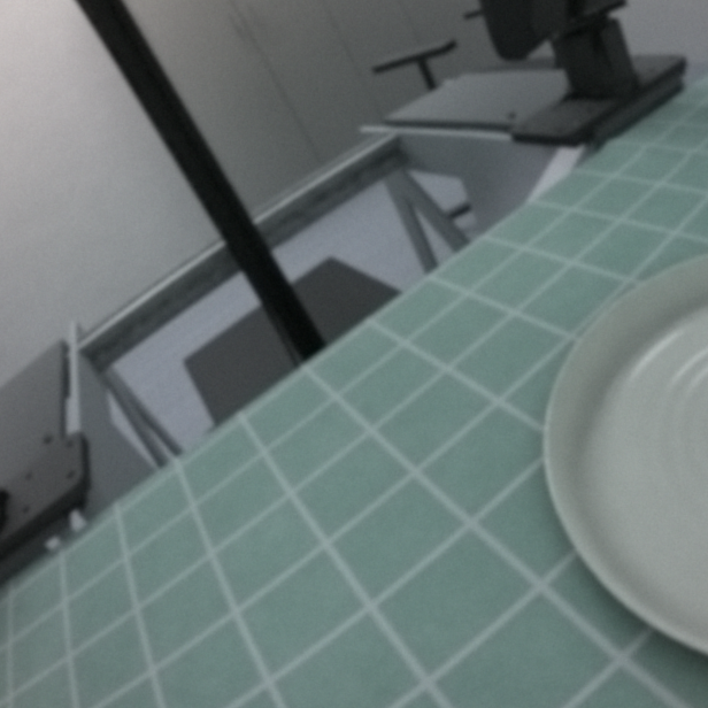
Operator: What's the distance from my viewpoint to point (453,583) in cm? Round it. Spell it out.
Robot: eighteen centimetres
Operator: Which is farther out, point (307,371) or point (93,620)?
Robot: point (307,371)
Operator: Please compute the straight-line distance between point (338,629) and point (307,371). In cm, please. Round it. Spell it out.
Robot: seventeen centimetres
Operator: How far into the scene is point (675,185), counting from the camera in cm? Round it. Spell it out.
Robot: thirty centimetres
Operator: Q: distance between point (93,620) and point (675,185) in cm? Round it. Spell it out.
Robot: forty-one centimetres
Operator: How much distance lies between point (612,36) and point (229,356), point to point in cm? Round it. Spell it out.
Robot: sixty-eight centimetres
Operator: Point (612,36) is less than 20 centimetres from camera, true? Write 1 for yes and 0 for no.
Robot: 0
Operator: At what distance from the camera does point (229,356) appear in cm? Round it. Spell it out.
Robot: eighty-six centimetres
